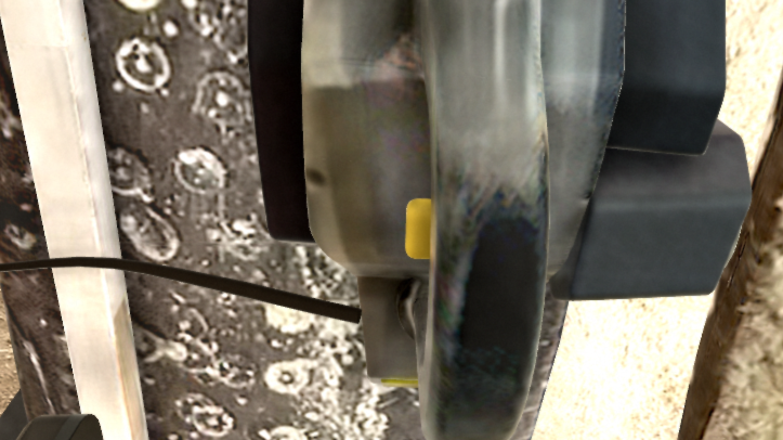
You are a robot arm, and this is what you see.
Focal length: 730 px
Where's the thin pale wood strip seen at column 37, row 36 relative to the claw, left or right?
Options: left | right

left

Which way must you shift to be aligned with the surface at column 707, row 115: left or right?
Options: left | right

right

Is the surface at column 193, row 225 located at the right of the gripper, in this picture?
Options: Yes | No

No

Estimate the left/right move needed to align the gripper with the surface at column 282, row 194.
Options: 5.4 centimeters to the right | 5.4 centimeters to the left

5.4 centimeters to the left

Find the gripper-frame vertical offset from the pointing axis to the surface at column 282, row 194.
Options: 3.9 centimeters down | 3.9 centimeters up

3.9 centimeters down

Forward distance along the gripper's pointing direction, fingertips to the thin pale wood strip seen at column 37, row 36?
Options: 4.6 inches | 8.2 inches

8.2 inches

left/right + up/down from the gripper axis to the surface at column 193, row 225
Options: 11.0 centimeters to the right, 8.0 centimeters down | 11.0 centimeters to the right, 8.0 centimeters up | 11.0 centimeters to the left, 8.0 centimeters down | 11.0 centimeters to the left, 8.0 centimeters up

11.0 centimeters to the left, 8.0 centimeters down

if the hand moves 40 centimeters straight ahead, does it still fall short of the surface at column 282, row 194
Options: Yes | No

No

